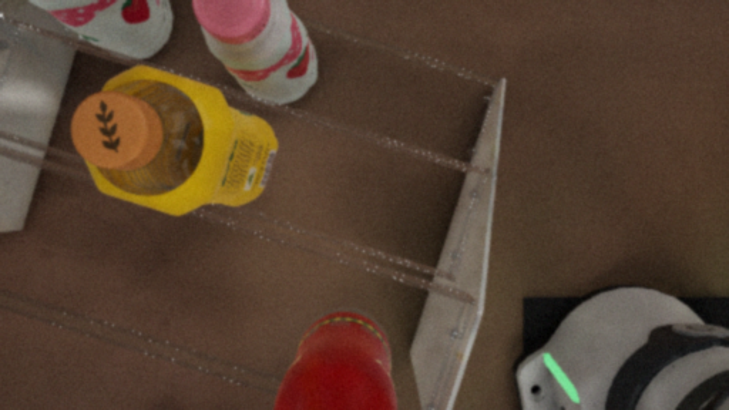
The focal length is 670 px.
[request] How far does the yellow drink bottle @ 238,164 sit from the spot at pixel 635,329, in m? Just the number.
[reply] 0.305
[request] Find the distance between the yellow drink bottle @ 238,164 and the camera. Answer in m. Just the number.
[reply] 0.366
[request] quick q: the spot at pixel 554,349 under 1.1 metres from the cam? True or false?
[reply] True.
[request] Is the spot at pixel 635,329 farther from the camera than the spot at pixel 578,60, or is it the other way around?
[reply] spot at pixel 578,60
[request] Can you tell how far the spot at pixel 551,43 is from the camera, in m? Just the number.
[reply] 0.559
